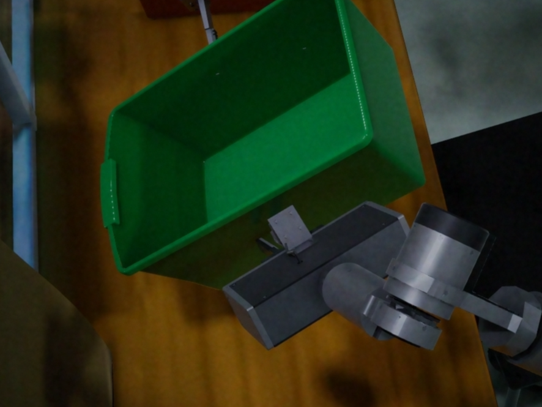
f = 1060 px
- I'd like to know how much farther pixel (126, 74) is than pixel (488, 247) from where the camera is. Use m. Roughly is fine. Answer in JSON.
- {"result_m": 0.72}
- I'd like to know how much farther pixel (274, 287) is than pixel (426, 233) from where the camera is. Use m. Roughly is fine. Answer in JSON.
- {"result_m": 0.14}
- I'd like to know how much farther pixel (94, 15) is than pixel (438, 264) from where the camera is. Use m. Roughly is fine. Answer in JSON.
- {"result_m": 0.82}
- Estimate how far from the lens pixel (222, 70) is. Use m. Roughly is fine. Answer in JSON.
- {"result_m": 1.18}
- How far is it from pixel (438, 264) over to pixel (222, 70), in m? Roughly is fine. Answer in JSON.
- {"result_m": 0.50}
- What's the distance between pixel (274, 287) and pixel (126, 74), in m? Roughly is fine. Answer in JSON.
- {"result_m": 0.69}
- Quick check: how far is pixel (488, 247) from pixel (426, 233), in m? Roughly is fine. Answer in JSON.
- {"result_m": 0.06}
